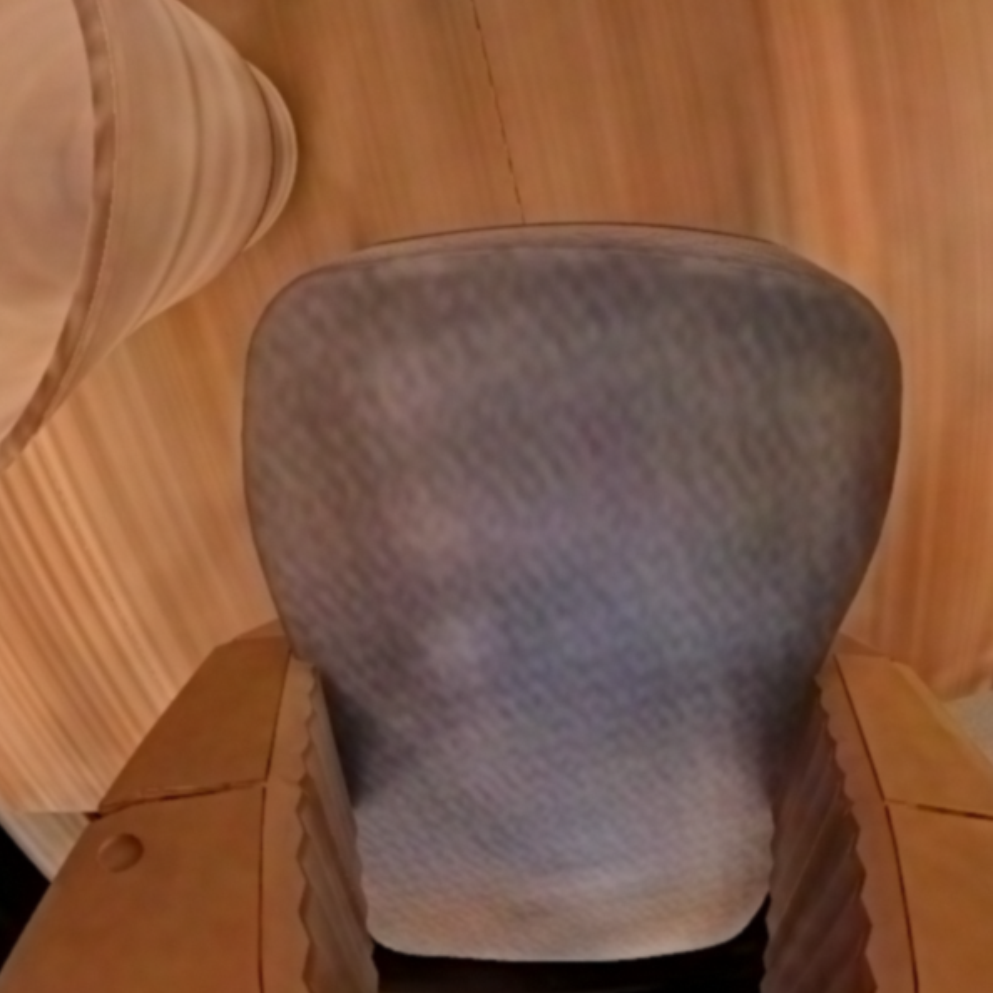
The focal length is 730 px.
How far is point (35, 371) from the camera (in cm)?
9.7
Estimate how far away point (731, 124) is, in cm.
14.1
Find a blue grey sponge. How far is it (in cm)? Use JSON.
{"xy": [552, 422], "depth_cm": 7.2}
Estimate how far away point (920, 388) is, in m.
0.17
